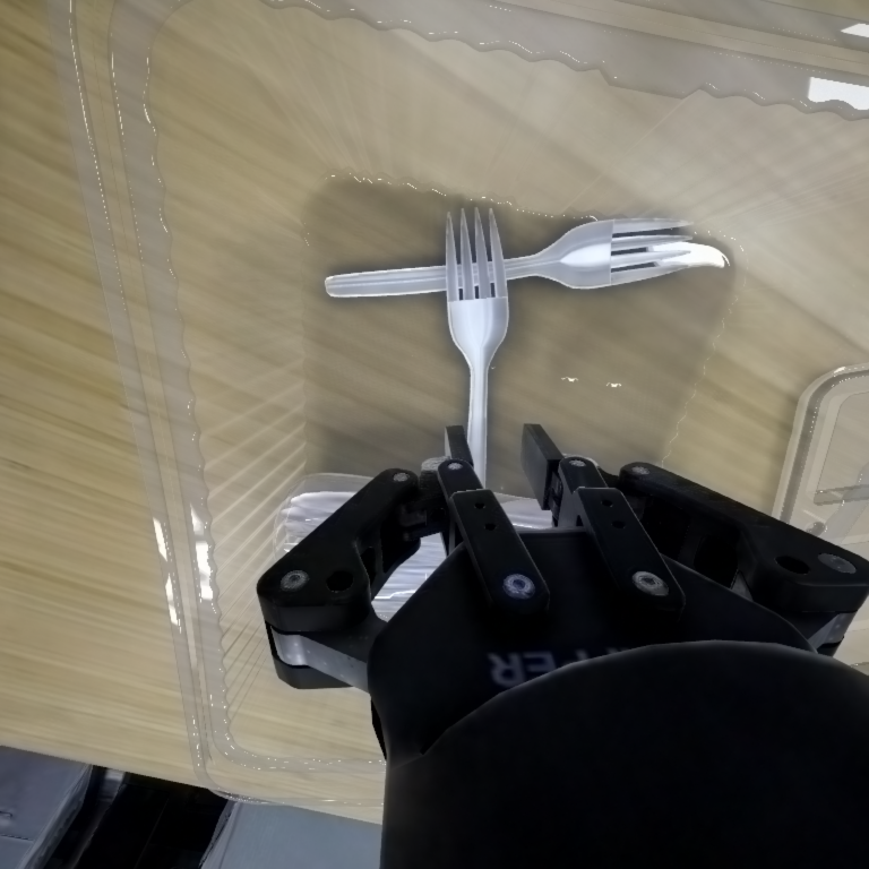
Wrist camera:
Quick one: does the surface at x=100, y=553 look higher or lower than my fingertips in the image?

lower

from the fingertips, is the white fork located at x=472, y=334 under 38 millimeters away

no

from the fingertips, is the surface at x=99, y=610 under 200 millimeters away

no

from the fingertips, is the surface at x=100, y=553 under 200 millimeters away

no

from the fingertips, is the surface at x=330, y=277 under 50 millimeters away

no

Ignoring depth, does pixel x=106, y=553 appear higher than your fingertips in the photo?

no

